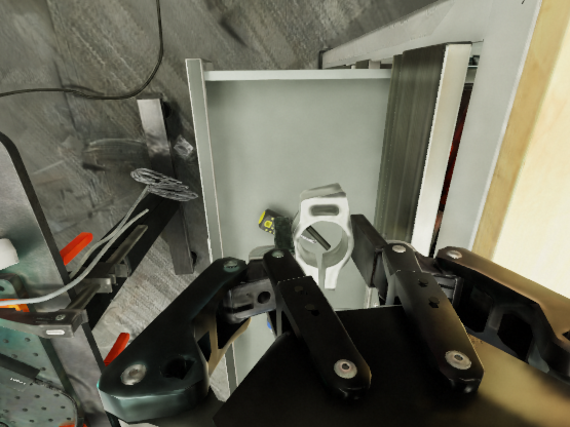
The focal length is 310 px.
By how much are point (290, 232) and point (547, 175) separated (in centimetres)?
15.3

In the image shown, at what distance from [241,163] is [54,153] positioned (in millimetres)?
888

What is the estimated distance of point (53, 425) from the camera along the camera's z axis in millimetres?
431

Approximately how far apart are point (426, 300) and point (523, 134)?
0.140 metres

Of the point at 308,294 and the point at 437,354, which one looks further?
the point at 308,294

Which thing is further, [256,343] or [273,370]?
[256,343]

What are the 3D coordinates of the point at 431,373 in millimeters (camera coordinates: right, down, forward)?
(33, 36, 68)

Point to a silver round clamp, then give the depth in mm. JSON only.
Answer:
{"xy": [328, 204], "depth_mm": 143}

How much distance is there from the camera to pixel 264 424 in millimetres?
60

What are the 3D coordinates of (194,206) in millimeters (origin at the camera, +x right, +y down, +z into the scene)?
(-322, -22, 1100)

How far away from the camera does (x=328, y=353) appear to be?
0.229 feet

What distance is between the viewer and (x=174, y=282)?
1.220 metres

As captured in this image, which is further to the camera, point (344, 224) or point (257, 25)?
point (257, 25)

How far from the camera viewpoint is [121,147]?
1007 millimetres

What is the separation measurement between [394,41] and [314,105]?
12.1 centimetres

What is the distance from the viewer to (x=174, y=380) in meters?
0.067

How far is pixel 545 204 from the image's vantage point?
182mm

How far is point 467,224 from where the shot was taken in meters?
0.215
